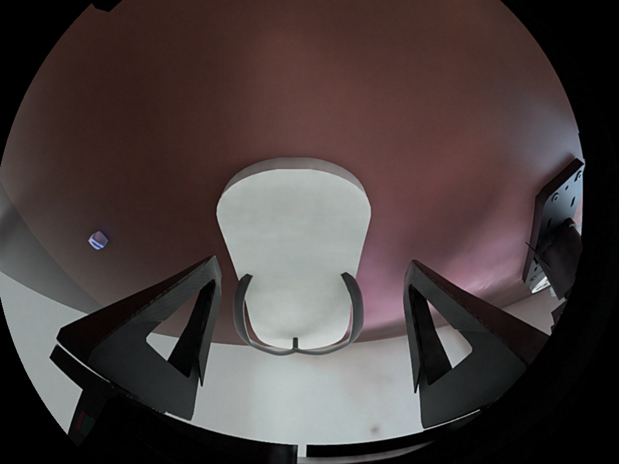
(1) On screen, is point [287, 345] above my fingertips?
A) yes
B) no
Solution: B)
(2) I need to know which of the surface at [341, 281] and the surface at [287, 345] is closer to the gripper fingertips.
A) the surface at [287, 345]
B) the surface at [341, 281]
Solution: B)
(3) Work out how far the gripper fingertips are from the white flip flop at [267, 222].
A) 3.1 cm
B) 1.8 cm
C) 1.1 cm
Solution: A)
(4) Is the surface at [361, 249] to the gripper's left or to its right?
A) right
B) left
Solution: A)
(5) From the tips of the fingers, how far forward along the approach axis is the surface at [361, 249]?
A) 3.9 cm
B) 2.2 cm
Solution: B)
